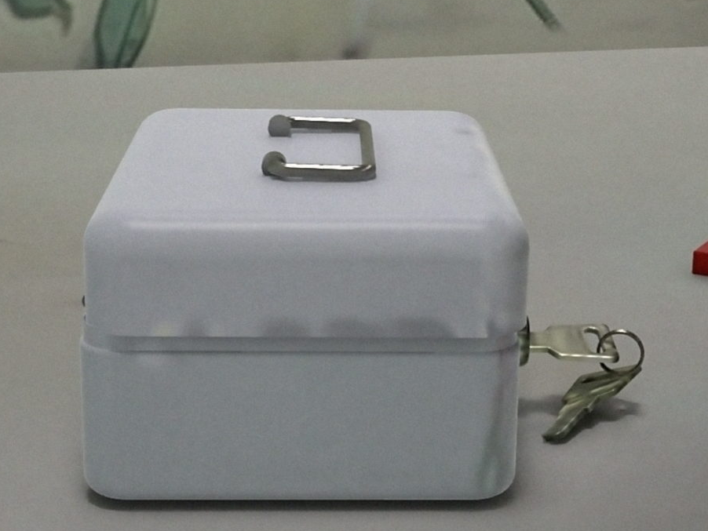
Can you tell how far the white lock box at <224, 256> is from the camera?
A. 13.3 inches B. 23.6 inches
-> A. 13.3 inches
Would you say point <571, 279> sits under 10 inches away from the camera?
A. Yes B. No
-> B. No
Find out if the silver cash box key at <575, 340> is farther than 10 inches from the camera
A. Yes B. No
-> A. Yes
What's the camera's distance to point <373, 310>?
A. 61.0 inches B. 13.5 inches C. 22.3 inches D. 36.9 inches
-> B. 13.5 inches
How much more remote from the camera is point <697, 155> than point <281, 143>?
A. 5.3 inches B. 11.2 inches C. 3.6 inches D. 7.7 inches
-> B. 11.2 inches
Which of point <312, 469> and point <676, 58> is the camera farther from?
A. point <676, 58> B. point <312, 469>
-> A. point <676, 58>
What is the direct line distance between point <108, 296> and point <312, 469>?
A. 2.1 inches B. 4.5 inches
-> A. 2.1 inches
